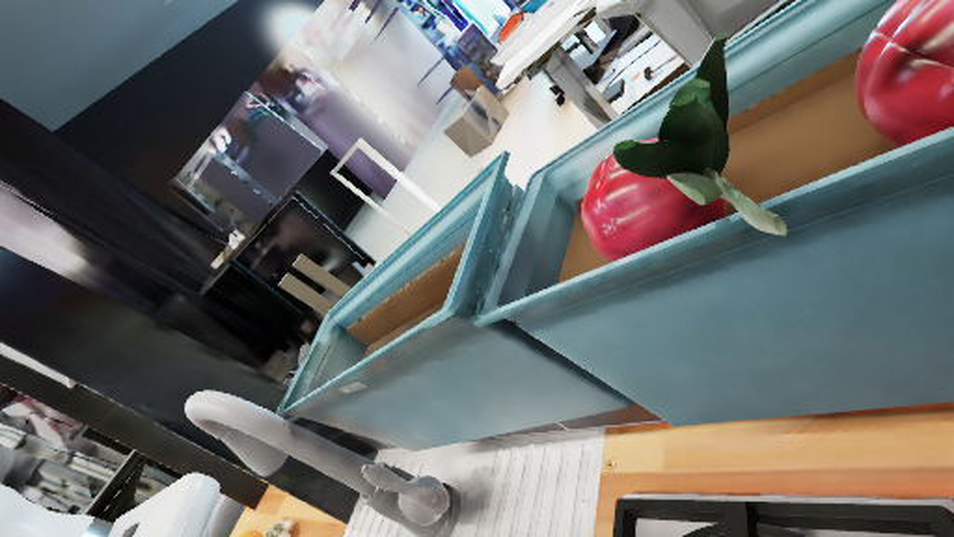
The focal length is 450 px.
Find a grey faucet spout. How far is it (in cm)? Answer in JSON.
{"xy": [233, 414], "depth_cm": 31.7}
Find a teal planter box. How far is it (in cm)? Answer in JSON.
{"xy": [407, 371], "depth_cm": 24.1}
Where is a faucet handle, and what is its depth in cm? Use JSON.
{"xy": [433, 504], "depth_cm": 32.3}
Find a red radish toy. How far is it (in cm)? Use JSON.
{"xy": [623, 220], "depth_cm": 13.5}
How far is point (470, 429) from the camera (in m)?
0.309
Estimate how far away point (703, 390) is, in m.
0.186
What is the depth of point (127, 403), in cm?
41.1
